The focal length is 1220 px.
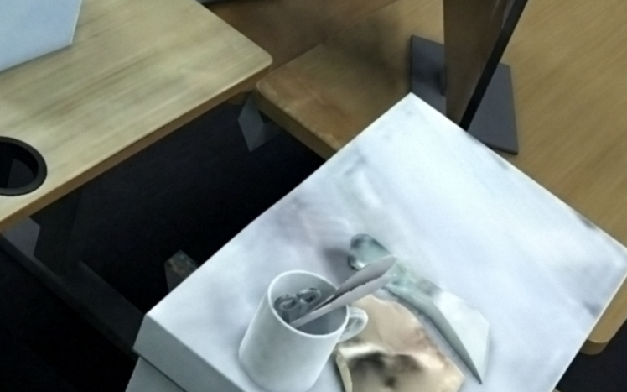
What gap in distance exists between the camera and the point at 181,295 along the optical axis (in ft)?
3.453

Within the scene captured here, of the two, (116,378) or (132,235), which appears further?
(132,235)

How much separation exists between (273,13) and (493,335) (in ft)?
2.905

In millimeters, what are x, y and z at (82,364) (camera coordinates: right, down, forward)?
(-420, 306, 2213)

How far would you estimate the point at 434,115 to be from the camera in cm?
137.6

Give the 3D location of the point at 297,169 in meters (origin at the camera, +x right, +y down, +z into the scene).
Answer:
(-0.038, -0.062, 2.800)

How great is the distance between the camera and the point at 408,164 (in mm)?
1295

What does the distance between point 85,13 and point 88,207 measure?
675 mm

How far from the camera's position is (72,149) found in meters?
1.406

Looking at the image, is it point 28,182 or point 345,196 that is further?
point 28,182

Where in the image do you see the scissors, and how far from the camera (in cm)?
(301,313), 98.5 cm

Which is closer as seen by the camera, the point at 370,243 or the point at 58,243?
the point at 370,243

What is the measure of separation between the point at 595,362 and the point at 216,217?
0.884 metres

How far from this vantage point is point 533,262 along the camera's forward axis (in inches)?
49.40

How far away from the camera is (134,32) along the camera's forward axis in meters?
1.603

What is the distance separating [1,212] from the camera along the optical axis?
1302 millimetres

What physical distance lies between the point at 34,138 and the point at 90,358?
910 millimetres

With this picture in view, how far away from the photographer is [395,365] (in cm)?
105.9
